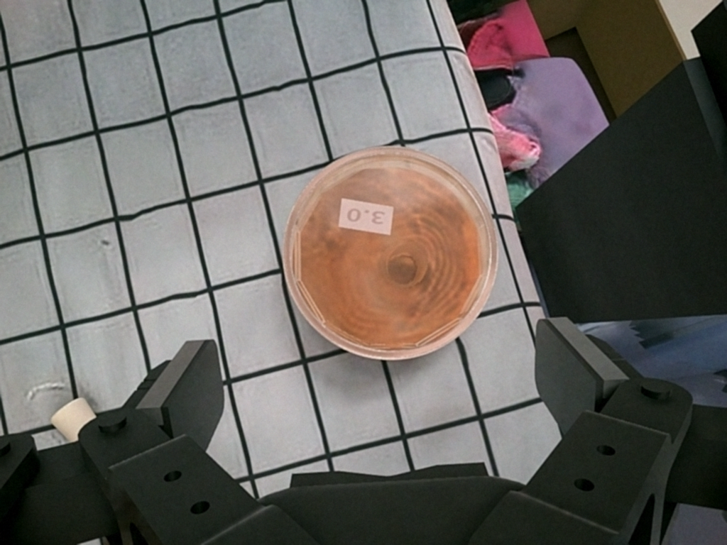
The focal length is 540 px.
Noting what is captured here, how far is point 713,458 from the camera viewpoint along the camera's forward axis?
0.094 meters

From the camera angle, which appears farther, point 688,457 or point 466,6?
point 466,6

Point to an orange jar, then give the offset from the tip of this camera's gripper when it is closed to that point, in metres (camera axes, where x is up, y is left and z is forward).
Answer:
(353, 273), offset (0.022, 0.008, 0.058)

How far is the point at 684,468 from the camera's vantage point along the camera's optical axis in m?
0.096

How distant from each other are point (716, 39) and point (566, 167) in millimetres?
187

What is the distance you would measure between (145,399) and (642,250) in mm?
365

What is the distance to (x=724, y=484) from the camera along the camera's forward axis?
95mm

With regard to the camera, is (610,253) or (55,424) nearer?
(55,424)

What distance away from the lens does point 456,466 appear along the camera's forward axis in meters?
0.086

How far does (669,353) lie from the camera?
1.811ft

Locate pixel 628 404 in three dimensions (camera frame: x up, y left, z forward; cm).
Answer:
(-2.4, -4.7, 9.6)

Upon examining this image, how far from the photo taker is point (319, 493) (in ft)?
0.264

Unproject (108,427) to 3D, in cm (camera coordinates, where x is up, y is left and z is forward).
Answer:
(-2.8, 4.6, 9.8)

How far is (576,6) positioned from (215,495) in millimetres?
900

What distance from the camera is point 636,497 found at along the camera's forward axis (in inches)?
2.65

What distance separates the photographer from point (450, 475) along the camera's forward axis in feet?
0.276

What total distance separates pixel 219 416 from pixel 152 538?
7.5cm
